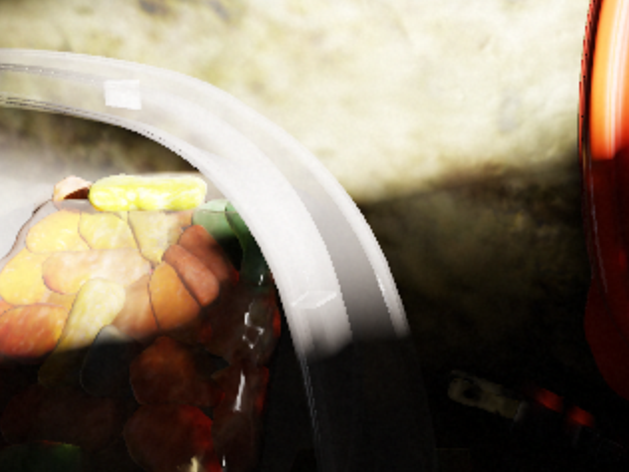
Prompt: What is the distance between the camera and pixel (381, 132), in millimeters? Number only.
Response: 191

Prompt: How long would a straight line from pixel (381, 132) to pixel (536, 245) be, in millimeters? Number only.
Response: 53

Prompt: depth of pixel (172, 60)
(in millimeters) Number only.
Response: 211

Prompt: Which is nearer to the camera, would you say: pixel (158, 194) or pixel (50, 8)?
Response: pixel (158, 194)

